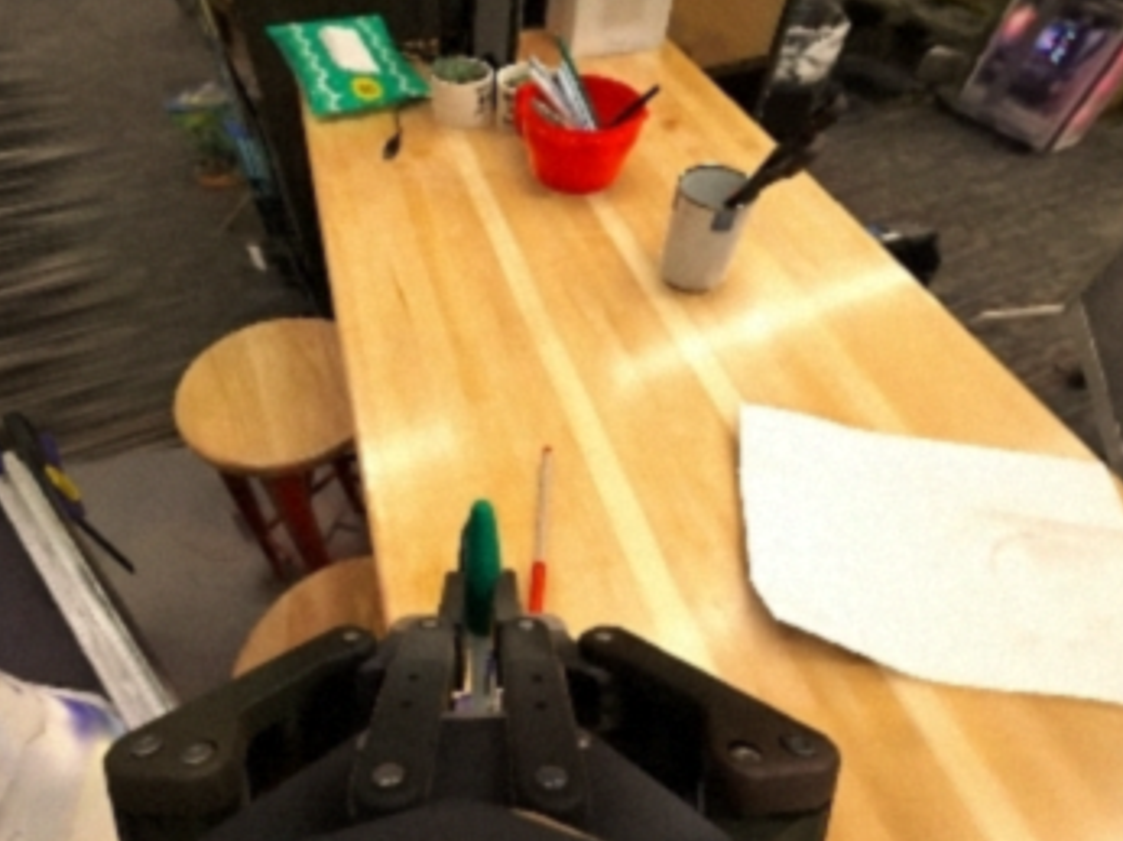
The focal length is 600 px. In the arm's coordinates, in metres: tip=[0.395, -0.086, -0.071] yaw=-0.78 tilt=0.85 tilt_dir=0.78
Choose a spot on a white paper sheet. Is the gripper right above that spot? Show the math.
White paper sheet: pixel (985, 560)
Going straight down, the gripper lands at: (482, 615)
Error right in the picture ≈ 0.365 m
Error up in the picture ≈ 0.125 m
Picture right, in the arm's axes = (cos(yaw), sin(yaw)) = (cos(-0.78), sin(-0.78)) = (0.711, -0.703)
Picture up, in the arm's axes = (-sin(yaw), cos(yaw)) = (0.703, 0.711)
Move = error right · picture right + error up · picture up = 0.365 · (0.711, -0.703) + 0.125 · (0.703, 0.711) = (0.347, -0.168) m
New position = tip + move = (0.395, -0.086) + (0.347, -0.168) = (0.742, -0.254) m
Length of the move = √(0.347² + (-0.168)²) = 0.386 m
Lined up (within 0.02 m)? 0.386 ≥ 0.02, so no
